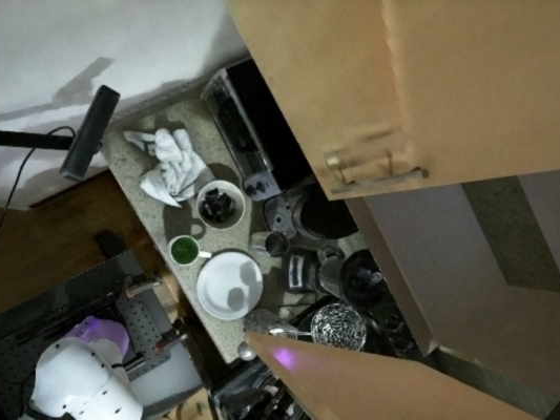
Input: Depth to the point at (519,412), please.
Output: approximately 57.6 centimetres
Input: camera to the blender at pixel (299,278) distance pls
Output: approximately 123.9 centimetres
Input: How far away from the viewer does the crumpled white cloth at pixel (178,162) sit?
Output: approximately 116.1 centimetres
